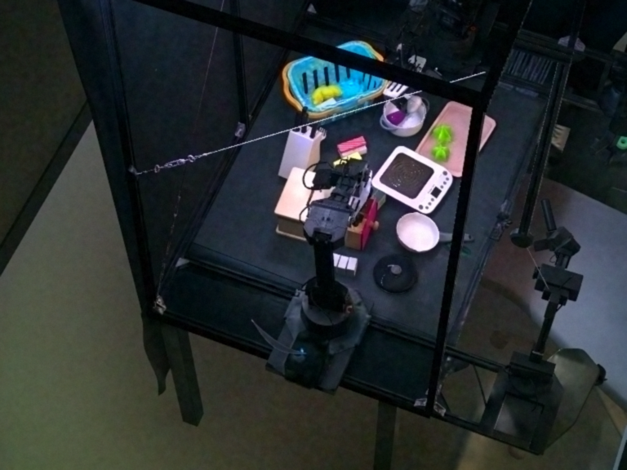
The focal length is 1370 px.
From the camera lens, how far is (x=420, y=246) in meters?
3.58

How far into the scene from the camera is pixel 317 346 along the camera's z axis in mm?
3347

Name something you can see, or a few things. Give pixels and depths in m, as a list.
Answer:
- white induction cooker [404,182]: 3.644 m
- black round toy pot lid [393,277]: 3.520 m
- yellow curved toy [326,93]: 3.794 m
- white pan [421,227]: 3.607 m

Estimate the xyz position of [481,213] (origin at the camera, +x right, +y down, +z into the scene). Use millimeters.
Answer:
(444, -57, 3634)

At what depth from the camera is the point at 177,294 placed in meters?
3.52

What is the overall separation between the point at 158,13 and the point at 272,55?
969 mm

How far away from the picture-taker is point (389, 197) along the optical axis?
3.64 metres

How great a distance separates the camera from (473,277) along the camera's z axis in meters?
3.54

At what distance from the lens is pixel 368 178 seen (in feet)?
11.45

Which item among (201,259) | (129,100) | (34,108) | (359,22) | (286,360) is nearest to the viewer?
(129,100)

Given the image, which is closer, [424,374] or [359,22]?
[424,374]

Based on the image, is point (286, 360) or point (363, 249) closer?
point (286, 360)

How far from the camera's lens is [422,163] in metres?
3.67

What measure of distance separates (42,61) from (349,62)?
2.15m

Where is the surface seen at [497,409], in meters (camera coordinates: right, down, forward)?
(0.446, 0.422, 3.321)

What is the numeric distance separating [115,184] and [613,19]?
159.9 centimetres

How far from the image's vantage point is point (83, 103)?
4.63 metres

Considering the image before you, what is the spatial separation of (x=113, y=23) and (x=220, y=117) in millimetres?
1002
